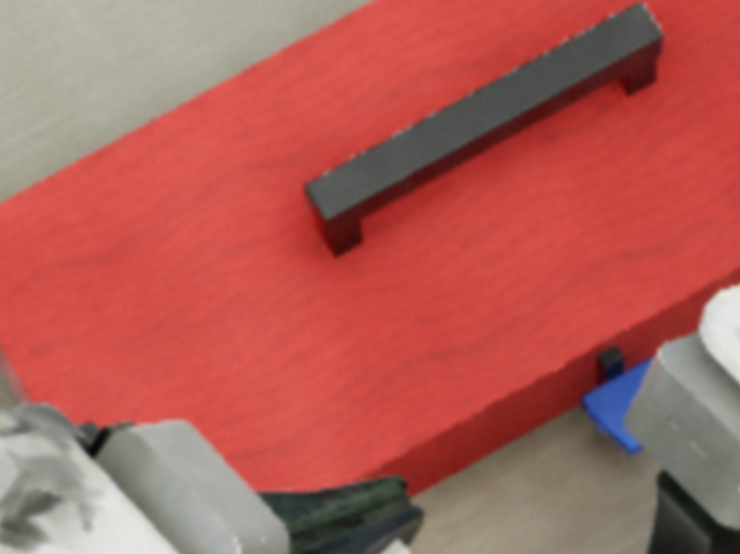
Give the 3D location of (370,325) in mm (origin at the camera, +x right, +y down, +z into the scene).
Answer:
(0, 14, 1483)

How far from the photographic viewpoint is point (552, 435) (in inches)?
59.54

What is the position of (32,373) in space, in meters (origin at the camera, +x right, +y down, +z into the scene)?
(-0.101, 0.029, 1.482)

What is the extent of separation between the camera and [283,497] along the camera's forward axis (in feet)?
3.79

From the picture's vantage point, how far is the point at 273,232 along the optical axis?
1.50 meters

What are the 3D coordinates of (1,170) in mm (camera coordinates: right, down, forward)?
(-116, -34, 1562)

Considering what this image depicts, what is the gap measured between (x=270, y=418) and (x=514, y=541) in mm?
86

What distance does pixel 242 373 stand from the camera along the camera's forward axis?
58.23 inches

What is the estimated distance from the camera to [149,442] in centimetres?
103.4

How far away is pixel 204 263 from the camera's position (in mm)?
1492

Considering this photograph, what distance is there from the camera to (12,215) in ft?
4.92

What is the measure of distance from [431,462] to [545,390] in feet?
0.13

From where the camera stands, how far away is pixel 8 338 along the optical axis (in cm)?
148.6

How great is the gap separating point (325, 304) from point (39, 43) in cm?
15.5

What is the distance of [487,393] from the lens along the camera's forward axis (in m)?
1.47
